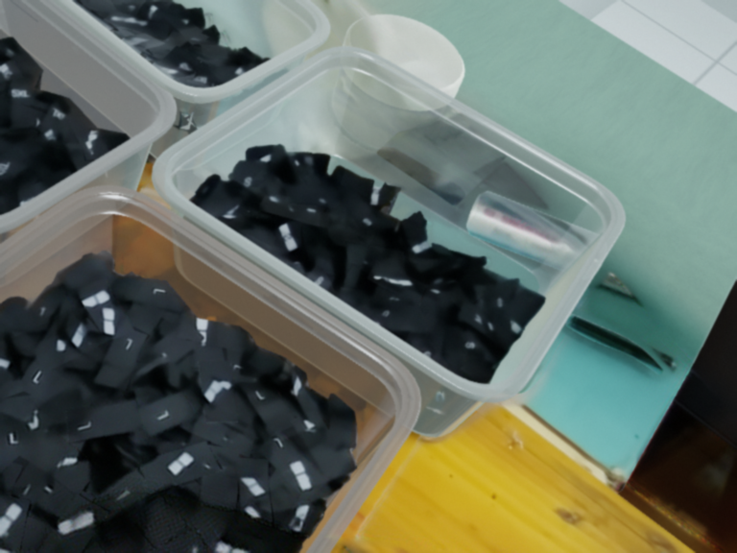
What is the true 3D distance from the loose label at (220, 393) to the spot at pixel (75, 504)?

2.8 inches

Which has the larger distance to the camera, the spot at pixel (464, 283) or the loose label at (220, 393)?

the spot at pixel (464, 283)

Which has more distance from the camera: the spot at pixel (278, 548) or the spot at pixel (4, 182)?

the spot at pixel (4, 182)

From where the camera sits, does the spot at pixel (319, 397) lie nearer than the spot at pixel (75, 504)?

no

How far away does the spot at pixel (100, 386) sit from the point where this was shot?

12.8 inches

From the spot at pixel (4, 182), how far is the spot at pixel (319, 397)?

6.7 inches

